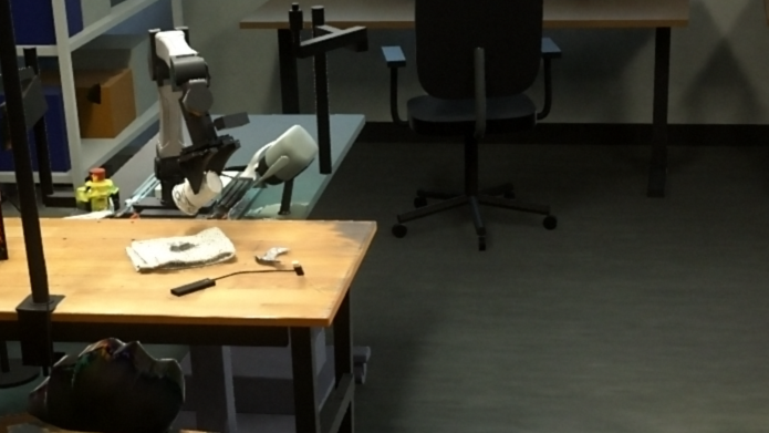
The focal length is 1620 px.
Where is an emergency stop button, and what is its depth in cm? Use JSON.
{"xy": [84, 195], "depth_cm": 404.0}
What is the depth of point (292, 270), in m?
3.339
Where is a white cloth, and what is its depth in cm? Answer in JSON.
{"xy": [146, 254], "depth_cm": 345.9}
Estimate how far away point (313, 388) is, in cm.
318.6
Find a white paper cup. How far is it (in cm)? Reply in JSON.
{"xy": [190, 200], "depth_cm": 354.8}
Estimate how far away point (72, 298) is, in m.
3.255
